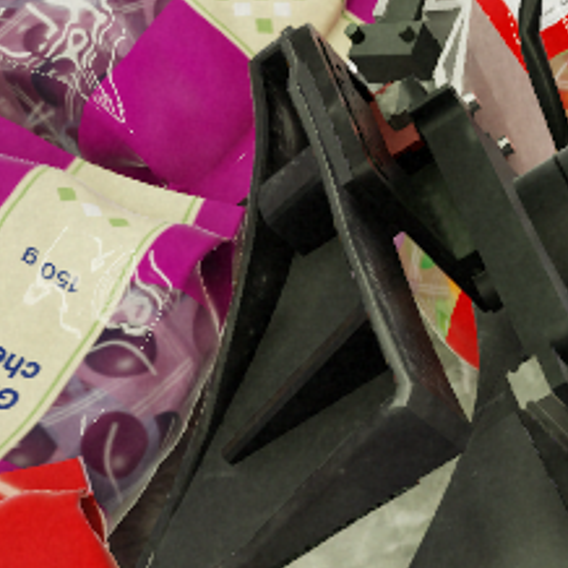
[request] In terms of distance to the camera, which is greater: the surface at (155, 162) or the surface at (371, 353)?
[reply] The surface at (155, 162).
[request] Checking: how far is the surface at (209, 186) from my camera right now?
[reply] 492mm.
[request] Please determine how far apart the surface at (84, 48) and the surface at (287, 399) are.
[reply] 271mm.
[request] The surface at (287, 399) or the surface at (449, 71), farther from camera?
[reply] The surface at (449, 71).
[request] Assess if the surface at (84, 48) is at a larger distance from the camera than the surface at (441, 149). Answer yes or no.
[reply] Yes.
